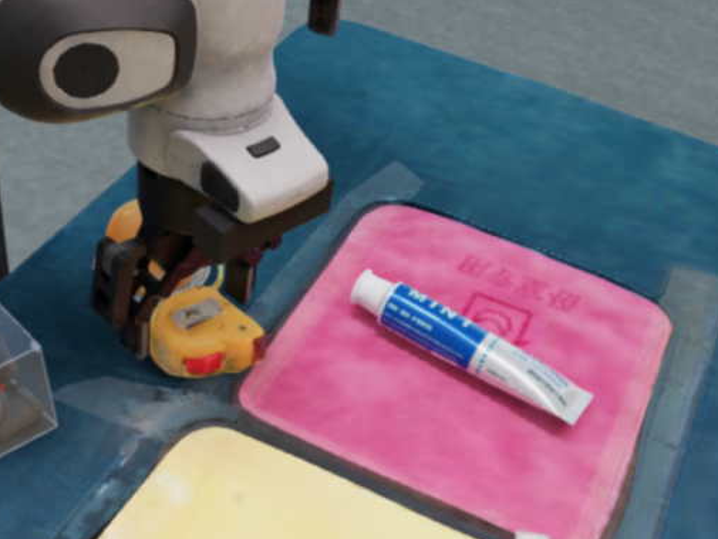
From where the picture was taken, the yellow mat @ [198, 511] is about 27.3 inches away.
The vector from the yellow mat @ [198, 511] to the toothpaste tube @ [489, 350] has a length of 9.5 inches.
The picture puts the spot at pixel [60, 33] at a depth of 20.4 inches.
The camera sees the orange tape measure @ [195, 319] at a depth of 30.3 inches.
